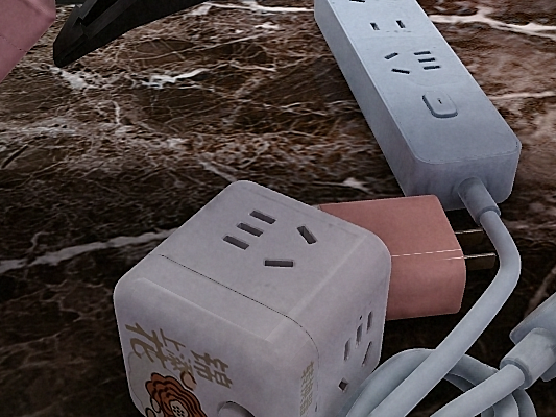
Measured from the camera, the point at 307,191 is 334 millimetres away.
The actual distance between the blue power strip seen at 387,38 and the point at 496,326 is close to 156 millimetres.
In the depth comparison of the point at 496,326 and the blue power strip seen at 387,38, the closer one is the point at 496,326.
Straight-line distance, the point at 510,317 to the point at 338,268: 94 millimetres.
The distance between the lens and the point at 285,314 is 202 millimetres.
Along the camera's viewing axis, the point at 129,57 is 417 millimetres out.
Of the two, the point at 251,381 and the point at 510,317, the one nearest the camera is the point at 251,381.
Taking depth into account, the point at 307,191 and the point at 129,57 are 139 millimetres apart.
